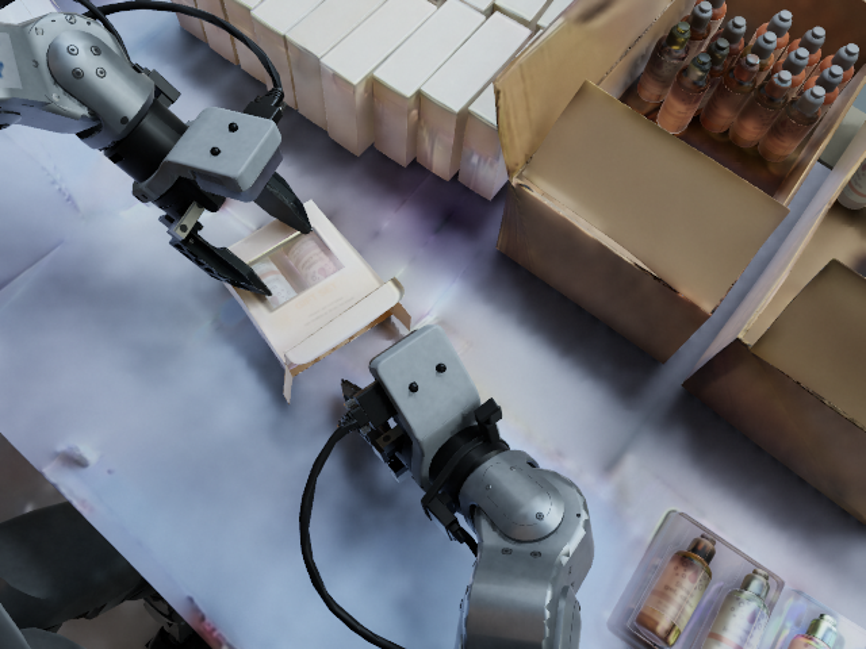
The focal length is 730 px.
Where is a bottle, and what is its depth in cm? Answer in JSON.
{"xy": [689, 575], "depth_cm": 47.0}
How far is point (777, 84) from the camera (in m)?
0.582
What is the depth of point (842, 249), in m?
0.608
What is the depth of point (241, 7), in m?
0.575
